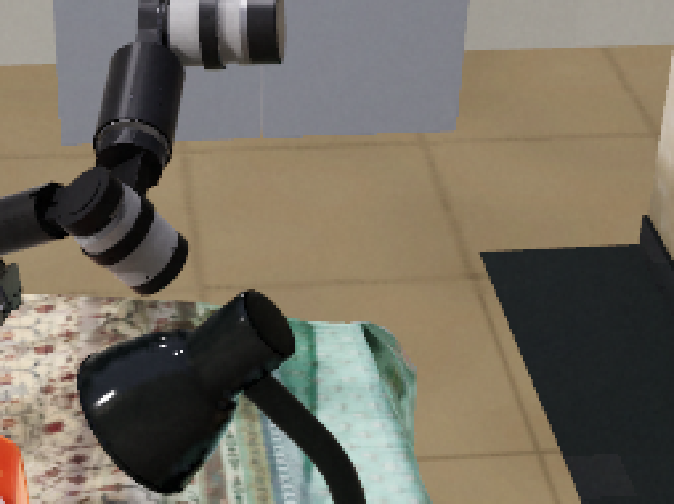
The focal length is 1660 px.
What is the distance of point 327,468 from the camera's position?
1.327 m

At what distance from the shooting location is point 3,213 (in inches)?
56.46

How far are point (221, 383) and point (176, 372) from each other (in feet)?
0.117

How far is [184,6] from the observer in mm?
1572

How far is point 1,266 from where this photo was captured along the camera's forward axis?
1.526 meters

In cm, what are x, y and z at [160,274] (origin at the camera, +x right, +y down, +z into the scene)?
(-15.2, 1.9, 142.3)

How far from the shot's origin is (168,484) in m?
1.293

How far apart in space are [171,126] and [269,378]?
304mm

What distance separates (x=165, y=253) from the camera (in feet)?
4.660

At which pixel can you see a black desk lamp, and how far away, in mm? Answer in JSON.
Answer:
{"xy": [187, 388], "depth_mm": 1266}

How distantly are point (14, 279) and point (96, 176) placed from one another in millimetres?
199

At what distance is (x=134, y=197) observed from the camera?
4.607 ft

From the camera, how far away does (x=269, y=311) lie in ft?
4.209

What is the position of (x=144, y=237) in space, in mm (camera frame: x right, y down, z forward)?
(-163, -12, 1401)

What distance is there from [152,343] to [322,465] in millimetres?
169
